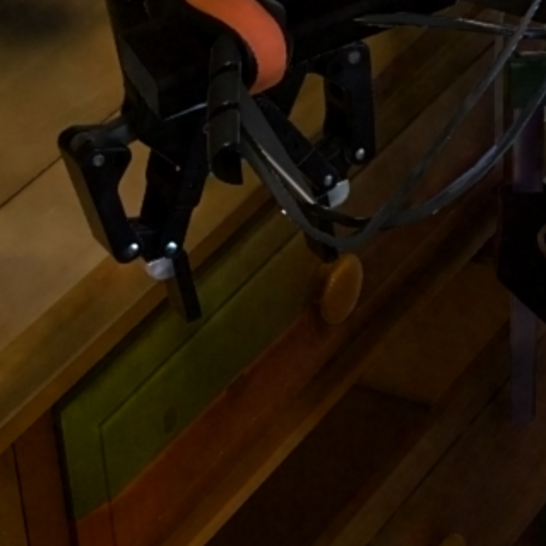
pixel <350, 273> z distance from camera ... 1.57 meters
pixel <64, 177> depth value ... 1.36 meters
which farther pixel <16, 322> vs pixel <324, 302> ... Pixel <324, 302>
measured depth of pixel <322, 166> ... 1.09 meters
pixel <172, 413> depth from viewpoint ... 1.46 meters
